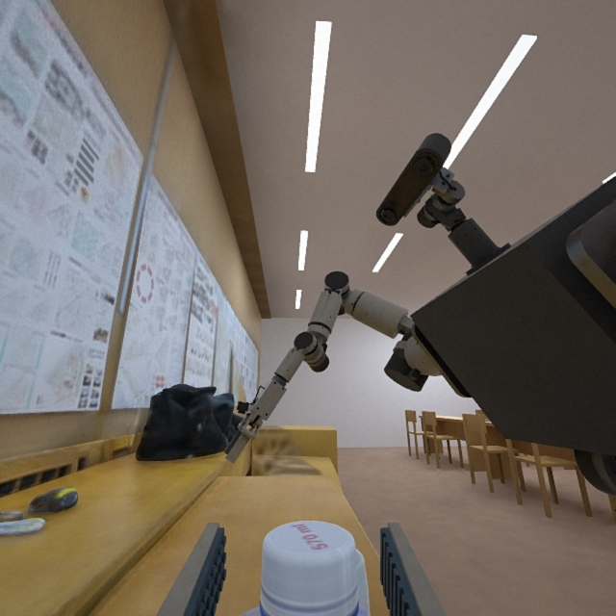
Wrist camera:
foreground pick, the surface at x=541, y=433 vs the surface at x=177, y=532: surface at x=541, y=433
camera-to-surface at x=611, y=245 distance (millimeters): 279
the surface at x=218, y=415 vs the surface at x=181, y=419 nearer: surface at x=181, y=419
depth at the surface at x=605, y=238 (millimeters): 281
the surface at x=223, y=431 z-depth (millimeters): 1490
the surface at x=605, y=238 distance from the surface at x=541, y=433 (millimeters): 307
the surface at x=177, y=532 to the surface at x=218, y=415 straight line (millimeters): 786
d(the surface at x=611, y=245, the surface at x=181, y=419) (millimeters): 1365
